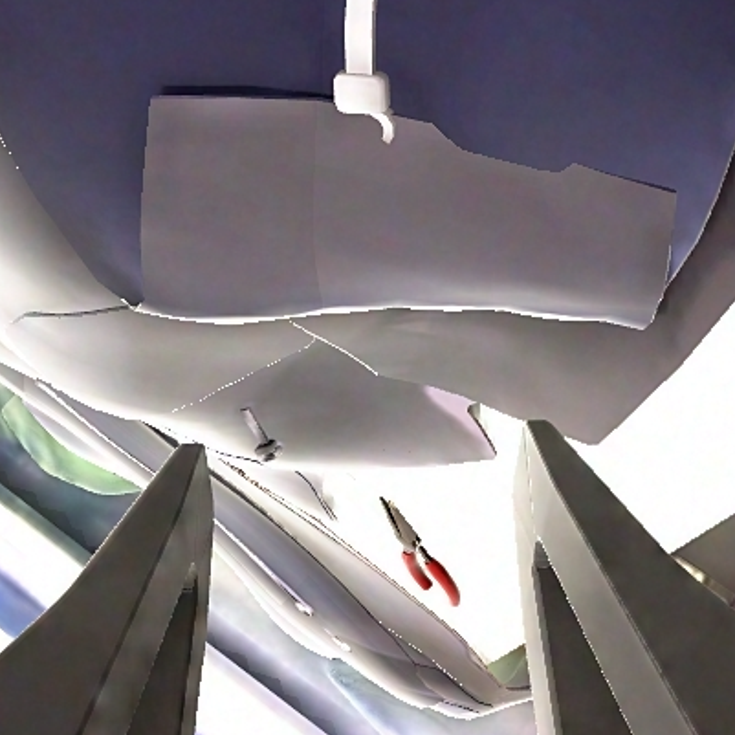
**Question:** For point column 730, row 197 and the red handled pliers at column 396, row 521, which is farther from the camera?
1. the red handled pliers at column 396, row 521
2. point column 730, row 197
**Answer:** 1.

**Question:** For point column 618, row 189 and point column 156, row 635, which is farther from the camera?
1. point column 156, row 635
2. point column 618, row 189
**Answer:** 2.

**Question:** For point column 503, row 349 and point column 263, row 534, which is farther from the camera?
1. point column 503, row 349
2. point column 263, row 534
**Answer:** 2.

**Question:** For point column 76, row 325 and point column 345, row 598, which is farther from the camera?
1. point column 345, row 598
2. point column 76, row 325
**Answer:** 1.

